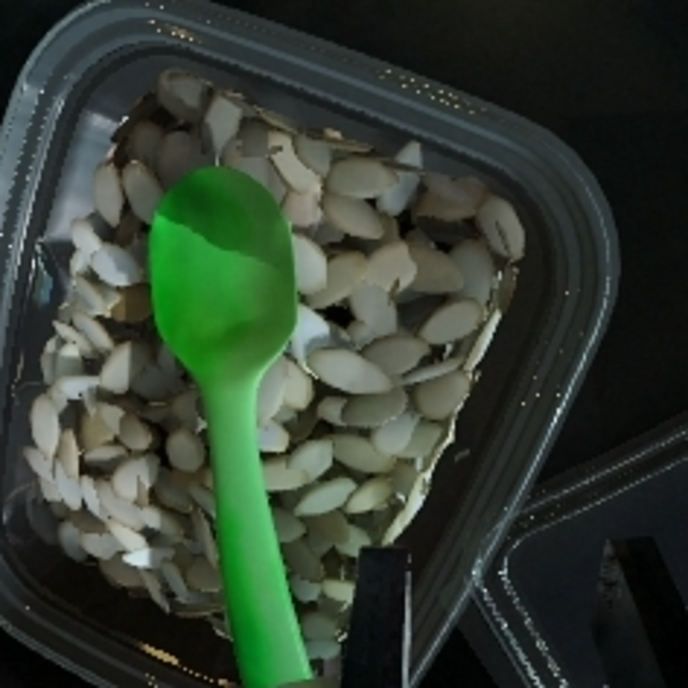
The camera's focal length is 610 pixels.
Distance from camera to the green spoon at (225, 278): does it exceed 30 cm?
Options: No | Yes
No
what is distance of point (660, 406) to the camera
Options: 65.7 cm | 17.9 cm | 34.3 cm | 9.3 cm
17.9 cm
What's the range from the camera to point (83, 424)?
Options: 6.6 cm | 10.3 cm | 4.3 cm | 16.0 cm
16.0 cm
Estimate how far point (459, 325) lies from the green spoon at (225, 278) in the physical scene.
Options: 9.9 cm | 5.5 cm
5.5 cm
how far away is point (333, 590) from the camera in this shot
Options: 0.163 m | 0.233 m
0.163 m
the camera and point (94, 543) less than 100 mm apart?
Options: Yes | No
No
